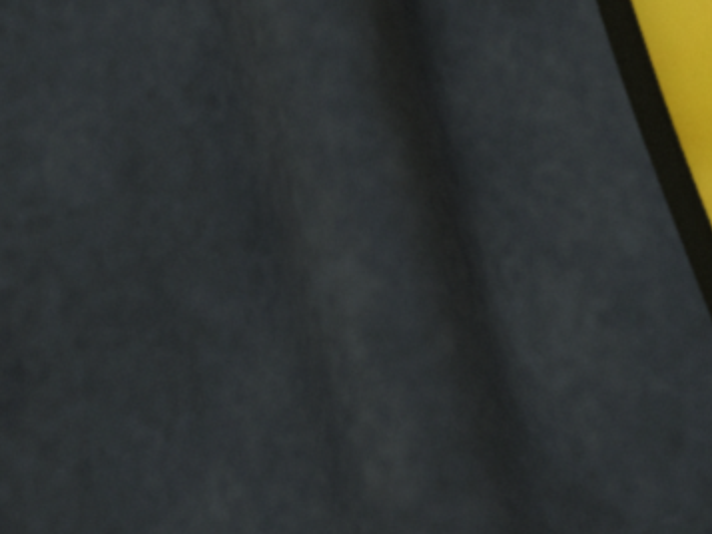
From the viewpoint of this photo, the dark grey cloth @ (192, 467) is 28 centimeters away.
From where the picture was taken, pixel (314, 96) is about 28 centimeters away.
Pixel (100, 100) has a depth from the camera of 30 centimeters.
